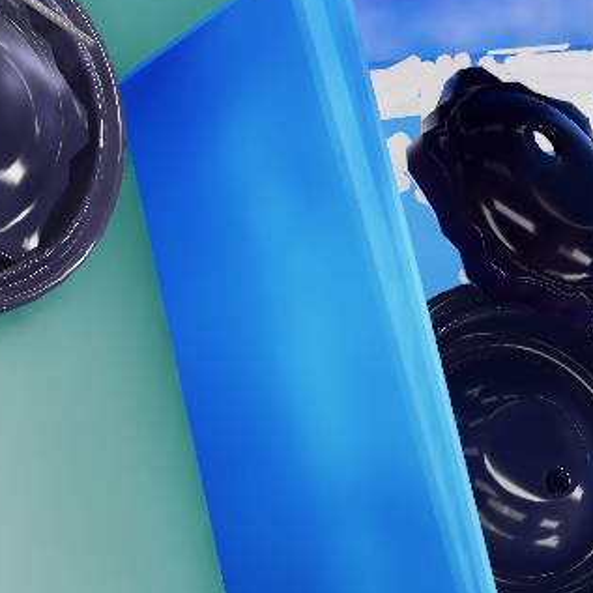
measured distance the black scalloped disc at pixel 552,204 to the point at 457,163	17 mm
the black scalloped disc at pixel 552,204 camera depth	430 mm
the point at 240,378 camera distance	400 mm
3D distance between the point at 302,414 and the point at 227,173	39 mm
